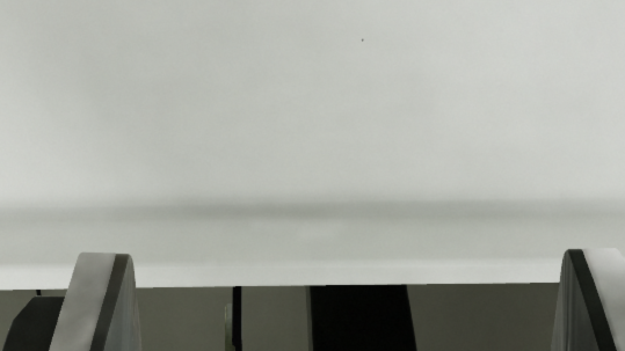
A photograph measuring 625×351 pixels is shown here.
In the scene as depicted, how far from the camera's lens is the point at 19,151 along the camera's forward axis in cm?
45.6

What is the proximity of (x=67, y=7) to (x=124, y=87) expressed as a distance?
37 millimetres

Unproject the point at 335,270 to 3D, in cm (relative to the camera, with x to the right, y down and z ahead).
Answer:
(0.9, 3.7, 46.1)

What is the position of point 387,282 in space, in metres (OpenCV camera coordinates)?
(0.030, 0.042, 0.466)

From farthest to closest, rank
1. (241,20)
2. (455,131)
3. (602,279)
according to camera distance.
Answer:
(455,131) > (241,20) > (602,279)

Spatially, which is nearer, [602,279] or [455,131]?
[602,279]

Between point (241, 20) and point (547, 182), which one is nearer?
point (241, 20)

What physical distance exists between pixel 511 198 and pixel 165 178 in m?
0.140

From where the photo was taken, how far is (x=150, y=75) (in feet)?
1.452

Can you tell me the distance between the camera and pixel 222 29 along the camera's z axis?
0.435 m

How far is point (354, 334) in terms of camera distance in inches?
30.14

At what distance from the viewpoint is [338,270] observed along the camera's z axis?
46.1 centimetres

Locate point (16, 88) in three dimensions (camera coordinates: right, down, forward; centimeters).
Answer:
(-11.0, -3.2, 44.3)

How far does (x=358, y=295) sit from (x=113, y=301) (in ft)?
2.185

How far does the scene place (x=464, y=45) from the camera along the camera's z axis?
0.442 metres

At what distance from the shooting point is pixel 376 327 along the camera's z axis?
30.40 inches

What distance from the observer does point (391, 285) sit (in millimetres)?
812

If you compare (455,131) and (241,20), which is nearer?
(241,20)

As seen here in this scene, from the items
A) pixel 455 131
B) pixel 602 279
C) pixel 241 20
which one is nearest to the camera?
pixel 602 279

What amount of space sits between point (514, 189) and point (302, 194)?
3.37 inches

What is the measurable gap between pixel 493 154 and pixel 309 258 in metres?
0.084

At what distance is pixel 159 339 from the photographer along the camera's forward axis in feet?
4.710
